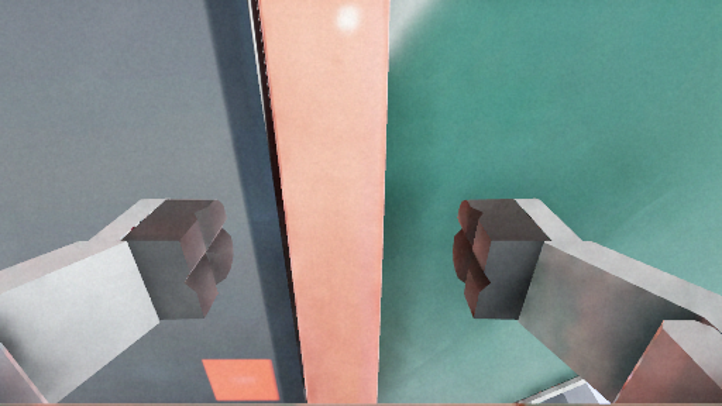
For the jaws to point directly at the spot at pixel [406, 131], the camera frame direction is up.
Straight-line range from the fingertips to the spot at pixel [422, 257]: 2.2 in.
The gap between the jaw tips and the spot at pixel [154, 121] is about 2.0 in.
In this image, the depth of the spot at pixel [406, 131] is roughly 3.8 in.
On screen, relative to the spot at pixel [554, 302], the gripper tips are higher.
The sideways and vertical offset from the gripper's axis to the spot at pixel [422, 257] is 1.0 in to the right and 1.4 in down.
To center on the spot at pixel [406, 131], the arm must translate right.
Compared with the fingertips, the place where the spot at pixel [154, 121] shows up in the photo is higher.
